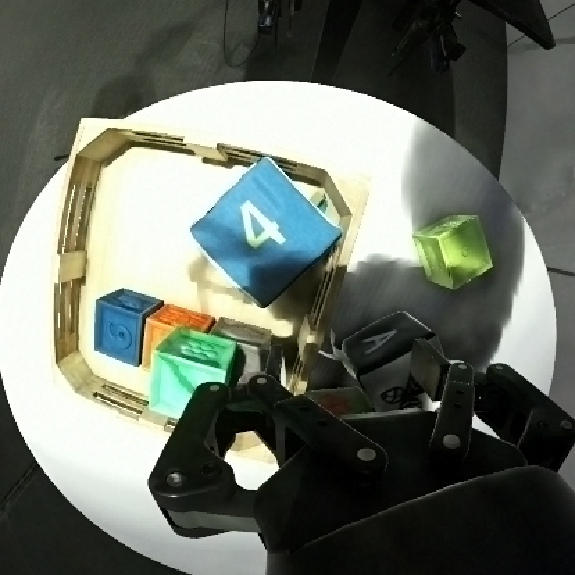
**what is distance of pixel (210, 472) to the camera
[meters]**
0.060

**I need the actual distance from pixel (210, 472) to the square toy located at (270, 217), not the on-screen one. [meters]**
0.156

**How far into the scene is the square toy located at (270, 217), counting from the camera in meters?**
0.185

**Which is farther from the spot the photo was taken from, pixel (325, 221) or pixel (34, 468)?**
pixel (34, 468)

**Pixel (231, 317) and pixel (529, 175): which of them is farther from the lens?**
pixel (529, 175)

**how far away is pixel (195, 304) from the camera in this shot
[meters]**
0.278

**distance camera pixel (149, 259)
[meters]**
0.268

**how far is it pixel (34, 468) to pixel (231, 317)
[meters]**
1.076

